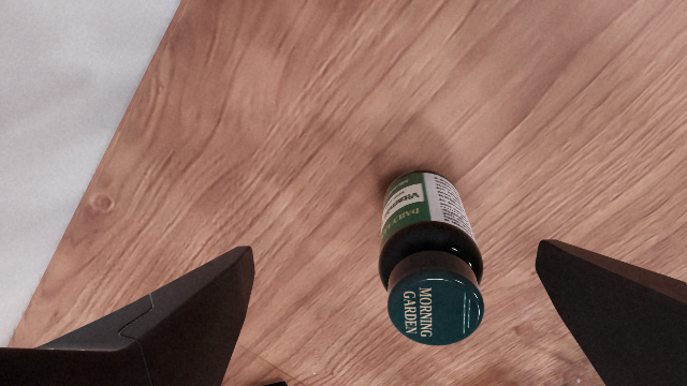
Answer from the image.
The actual distance between pixel (335, 24) and the pill bottle at (422, 285) is close to 0.153m.
Pixel (97, 282) lies at roughly 0.316m from the camera.
Pixel (586, 305) sits 0.088m from the camera.
In this image, the depth of the pill bottle at (422, 285) is roughly 0.141m.
Along the optical axis, pixel (574, 25) lies beyond pixel (603, 370) by 0.106m.
